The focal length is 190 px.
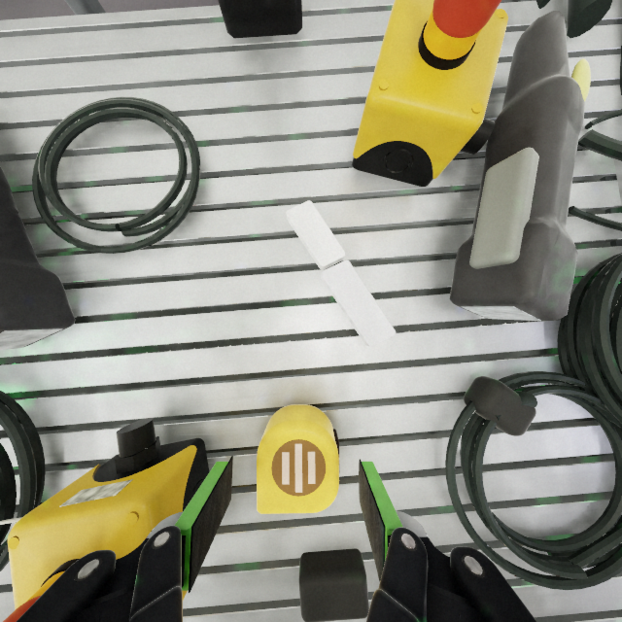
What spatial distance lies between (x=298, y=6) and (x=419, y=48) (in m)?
0.140

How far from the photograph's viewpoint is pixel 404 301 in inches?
6.29

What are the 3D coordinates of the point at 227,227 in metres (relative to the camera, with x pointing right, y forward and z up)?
(-0.073, 0.163, 0.073)

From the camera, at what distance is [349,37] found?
6.79 inches

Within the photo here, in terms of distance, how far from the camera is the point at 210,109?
16.9 cm

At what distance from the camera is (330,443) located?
0.122 metres

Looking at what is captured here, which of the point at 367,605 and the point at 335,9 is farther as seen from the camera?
the point at 335,9

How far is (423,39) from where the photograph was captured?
0.105 meters

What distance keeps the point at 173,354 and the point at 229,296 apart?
0.068 meters

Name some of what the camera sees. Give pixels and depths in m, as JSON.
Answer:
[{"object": "tape measure", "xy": [293, 482], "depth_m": 0.119}]

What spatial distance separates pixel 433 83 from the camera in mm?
109

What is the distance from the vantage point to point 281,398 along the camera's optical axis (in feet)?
0.510

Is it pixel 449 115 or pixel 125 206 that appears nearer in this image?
pixel 449 115

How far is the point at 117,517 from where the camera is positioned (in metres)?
0.097

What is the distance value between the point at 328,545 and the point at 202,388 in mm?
163

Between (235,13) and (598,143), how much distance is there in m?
0.329

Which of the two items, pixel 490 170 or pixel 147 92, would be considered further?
pixel 147 92

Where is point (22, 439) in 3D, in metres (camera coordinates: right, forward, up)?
(-0.210, 0.135, -0.094)
